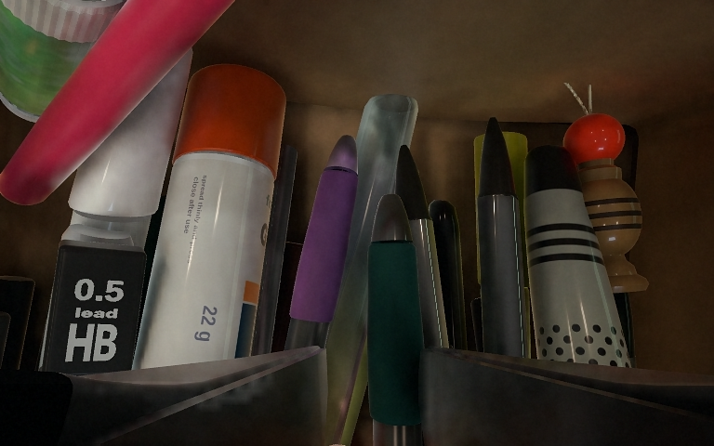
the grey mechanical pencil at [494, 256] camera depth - 4 in
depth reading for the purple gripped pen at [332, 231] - 4 in
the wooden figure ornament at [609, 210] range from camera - 4 in
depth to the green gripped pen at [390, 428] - 3 in
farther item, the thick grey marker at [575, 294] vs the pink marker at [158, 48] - the thick grey marker
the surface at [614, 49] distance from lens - 4 in
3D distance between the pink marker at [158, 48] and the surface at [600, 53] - 3 in
